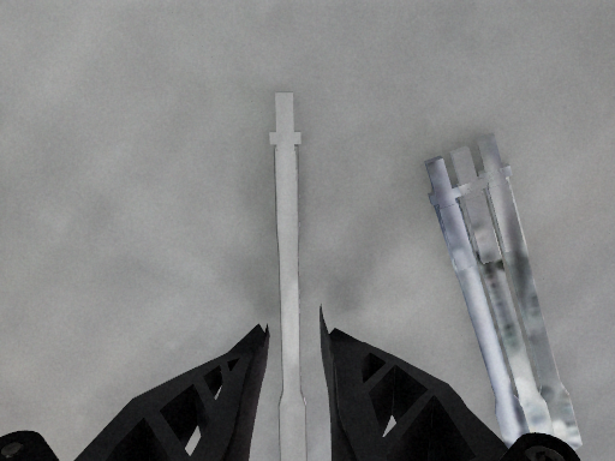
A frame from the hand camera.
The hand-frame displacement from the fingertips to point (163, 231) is 3.1 cm left, 2.1 cm up and 0.7 cm forward.
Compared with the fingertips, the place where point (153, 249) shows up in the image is higher.
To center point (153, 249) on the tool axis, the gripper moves 3.4 cm left and 1.7 cm up.
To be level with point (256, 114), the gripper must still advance 0.7 cm.
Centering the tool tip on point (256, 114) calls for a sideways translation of 0.8 cm left.
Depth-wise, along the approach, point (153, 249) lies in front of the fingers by 0.7 cm.
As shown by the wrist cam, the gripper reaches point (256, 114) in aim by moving up.
